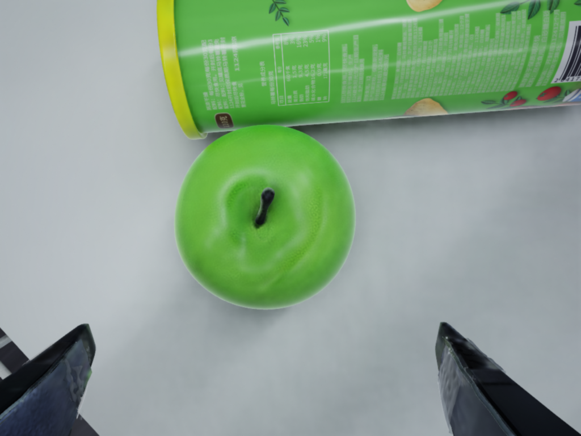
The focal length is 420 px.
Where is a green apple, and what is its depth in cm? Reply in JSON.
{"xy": [269, 248], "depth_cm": 15.6}
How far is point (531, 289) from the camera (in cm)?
22.3
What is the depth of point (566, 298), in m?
0.22
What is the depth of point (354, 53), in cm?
16.7
